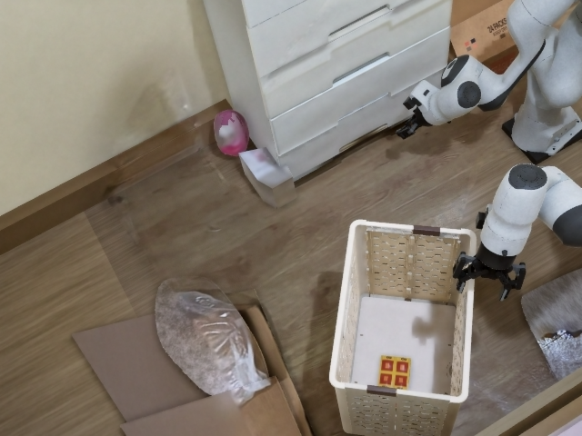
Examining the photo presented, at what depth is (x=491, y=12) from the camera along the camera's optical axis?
2420mm

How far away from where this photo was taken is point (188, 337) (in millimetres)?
2245

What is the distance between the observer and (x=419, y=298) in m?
2.183

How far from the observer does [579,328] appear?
84.85 inches

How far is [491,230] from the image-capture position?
4.972ft

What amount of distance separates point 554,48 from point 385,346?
94.5 cm

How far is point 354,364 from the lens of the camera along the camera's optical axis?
211.5 centimetres

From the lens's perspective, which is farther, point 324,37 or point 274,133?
point 274,133

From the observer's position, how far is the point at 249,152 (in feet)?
7.940

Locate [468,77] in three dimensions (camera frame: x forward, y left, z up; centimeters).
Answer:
(202.3, -46.4, 36.7)

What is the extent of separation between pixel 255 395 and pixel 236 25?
993 millimetres

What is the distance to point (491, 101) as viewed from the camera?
208.4cm

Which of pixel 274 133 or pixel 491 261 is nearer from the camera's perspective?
pixel 491 261

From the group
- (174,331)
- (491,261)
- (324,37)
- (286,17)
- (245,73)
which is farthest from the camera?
(174,331)

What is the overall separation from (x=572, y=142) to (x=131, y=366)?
4.990 feet

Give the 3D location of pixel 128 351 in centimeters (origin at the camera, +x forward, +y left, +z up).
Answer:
(227.1, 47.6, -39.0)

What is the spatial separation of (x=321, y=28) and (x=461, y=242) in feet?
2.098
